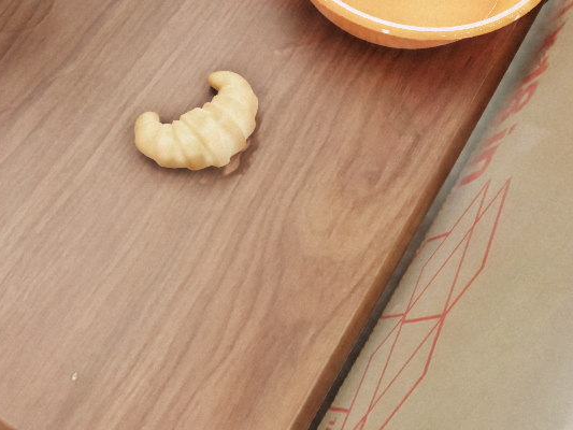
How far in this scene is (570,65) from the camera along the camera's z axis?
35.8cm

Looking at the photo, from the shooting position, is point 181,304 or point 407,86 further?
point 407,86

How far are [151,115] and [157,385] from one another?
0.434 ft

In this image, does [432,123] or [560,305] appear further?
[432,123]

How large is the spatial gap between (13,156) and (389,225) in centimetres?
19.1

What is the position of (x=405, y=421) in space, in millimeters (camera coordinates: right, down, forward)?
(44, 77, 271)

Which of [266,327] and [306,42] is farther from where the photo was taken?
[306,42]

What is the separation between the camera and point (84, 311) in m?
0.336

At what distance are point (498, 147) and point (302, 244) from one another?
0.372 ft

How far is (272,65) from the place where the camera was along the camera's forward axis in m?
0.390

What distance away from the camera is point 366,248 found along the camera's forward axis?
0.359m

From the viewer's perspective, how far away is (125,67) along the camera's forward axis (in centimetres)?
38.2

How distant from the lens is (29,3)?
39.0cm

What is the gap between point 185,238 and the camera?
35.2 cm

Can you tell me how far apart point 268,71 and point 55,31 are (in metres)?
0.116

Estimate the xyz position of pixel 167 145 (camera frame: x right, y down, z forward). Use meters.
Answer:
(-0.058, -0.033, 0.349)

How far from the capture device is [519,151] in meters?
0.345
